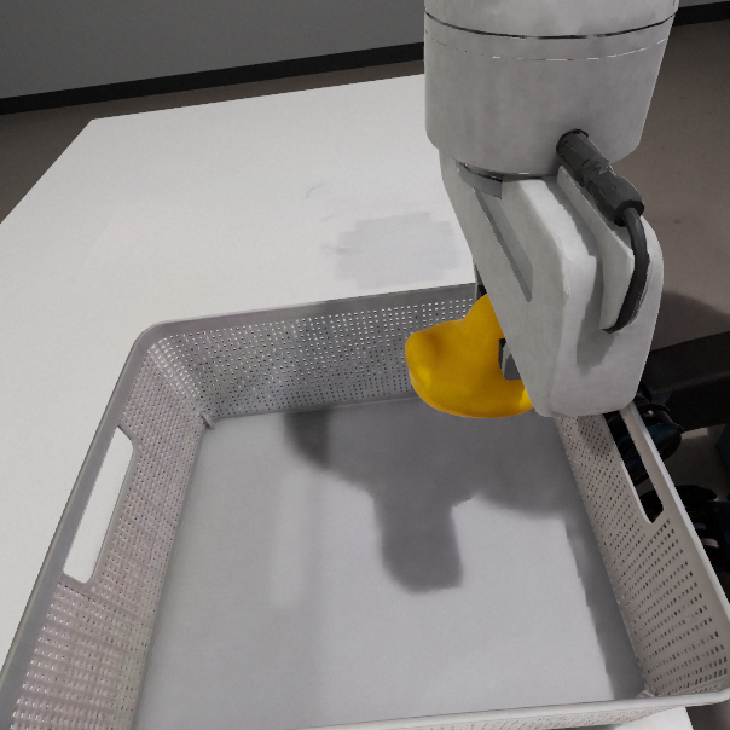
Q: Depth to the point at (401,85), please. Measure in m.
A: 1.019 m
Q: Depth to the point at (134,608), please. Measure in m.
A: 0.378 m
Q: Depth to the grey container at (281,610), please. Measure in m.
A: 0.392 m
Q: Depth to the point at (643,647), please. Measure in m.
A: 0.325 m
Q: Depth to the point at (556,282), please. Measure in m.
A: 0.165 m
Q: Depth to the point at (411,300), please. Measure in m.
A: 0.417 m
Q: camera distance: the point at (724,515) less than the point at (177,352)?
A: no
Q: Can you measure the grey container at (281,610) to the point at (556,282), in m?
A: 0.324 m
